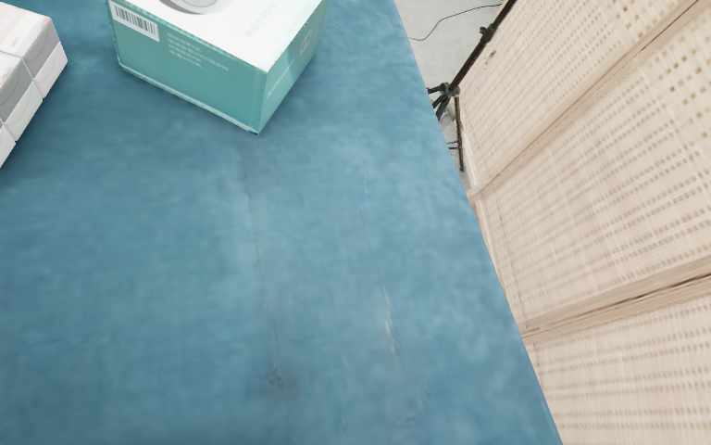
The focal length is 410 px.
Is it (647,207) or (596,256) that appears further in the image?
(596,256)

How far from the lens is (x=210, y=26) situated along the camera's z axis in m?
0.382

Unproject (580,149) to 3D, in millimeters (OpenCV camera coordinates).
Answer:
(601, -194, 1102)

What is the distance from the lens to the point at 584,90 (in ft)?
3.564

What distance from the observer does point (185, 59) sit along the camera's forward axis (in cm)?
40.0

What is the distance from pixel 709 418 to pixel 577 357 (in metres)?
0.313

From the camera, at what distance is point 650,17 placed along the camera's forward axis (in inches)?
36.27

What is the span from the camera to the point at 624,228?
0.960 metres

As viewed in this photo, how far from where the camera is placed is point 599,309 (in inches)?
39.30

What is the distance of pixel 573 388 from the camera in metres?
1.060

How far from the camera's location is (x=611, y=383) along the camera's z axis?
37.75 inches

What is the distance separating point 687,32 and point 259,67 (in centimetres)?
95.1

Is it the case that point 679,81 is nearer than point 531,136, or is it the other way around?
point 679,81

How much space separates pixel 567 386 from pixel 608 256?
361mm

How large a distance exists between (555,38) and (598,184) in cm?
45.6

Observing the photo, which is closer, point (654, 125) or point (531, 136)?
point (654, 125)

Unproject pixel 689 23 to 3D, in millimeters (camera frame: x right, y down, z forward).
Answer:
(693, -412, 859)
